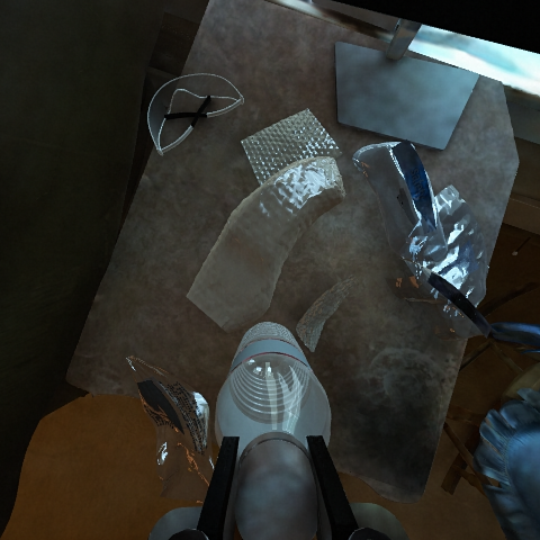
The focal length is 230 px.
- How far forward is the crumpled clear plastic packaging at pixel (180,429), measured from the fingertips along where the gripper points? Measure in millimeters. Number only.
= 208
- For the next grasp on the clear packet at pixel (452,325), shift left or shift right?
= right
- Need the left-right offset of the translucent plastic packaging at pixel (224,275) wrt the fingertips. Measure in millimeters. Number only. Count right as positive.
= -60
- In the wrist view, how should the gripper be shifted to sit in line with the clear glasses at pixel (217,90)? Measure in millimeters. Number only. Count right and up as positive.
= [-75, +359]
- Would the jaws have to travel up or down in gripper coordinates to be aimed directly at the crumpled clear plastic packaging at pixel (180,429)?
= down
